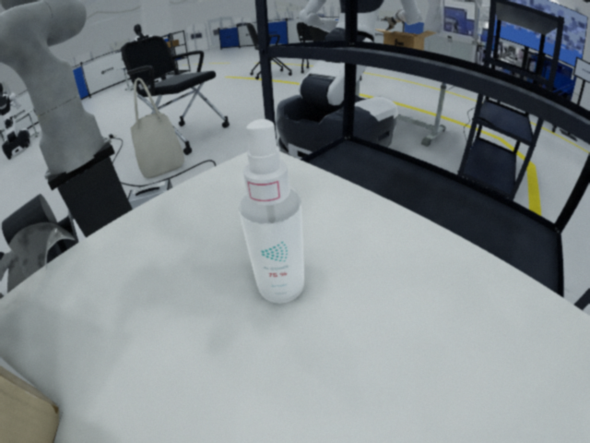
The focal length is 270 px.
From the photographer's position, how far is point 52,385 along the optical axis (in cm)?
13.3

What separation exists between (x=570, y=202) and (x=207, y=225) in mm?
891

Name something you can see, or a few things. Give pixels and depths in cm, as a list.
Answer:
- tote (156, 143): 142.8 cm
- chair (149, 66): 134.7 cm
- rack (485, 178): 136.0 cm
- white spray bottle (281, 272): 18.2 cm

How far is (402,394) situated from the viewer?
0.144 m

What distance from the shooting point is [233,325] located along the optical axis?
19.4 centimetres

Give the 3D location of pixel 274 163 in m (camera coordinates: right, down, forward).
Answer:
(-0.011, -0.031, 0.142)

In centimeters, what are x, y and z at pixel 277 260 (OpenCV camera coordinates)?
(-1.1, 2.6, 17.3)

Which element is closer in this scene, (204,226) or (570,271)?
(204,226)

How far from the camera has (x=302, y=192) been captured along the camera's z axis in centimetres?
32.5

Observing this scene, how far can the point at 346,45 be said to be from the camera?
70.8 cm

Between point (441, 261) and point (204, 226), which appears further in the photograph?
point (204, 226)

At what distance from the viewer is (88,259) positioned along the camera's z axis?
9.83 inches

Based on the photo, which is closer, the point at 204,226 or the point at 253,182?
the point at 253,182

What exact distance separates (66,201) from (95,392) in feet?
1.571

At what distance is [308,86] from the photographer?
4.211 ft

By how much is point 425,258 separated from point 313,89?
1.259 metres

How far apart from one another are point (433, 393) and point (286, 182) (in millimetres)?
173

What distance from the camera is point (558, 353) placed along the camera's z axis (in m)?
0.133
